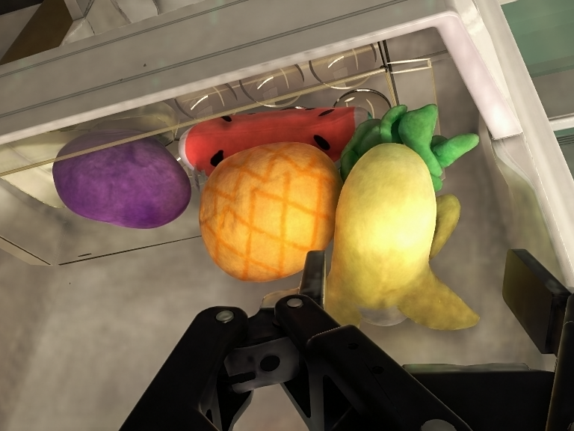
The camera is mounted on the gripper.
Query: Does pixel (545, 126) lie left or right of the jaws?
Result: I'm going with right.
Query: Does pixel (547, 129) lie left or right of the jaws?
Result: I'm going with right.
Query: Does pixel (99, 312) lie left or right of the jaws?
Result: I'm going with left.
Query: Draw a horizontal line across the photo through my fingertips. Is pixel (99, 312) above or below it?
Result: In the photo, pixel (99, 312) is below the fingertips.
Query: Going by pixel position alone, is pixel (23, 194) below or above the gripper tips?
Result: Pixel (23, 194) appears above the gripper tips in the image.
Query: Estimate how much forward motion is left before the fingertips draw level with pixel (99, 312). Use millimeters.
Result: Pixel (99, 312): 180 mm.
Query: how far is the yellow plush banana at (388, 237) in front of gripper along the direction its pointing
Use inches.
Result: 1.5 in more.
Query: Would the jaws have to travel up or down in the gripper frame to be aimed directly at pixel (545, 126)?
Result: For pointing at pixel (545, 126), the required vertical shift in the gripper frame is up.
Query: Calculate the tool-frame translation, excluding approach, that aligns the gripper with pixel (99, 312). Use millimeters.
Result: You'd move 242 mm to the left and 132 mm down.
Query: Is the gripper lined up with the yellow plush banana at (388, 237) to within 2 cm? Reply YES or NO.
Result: YES
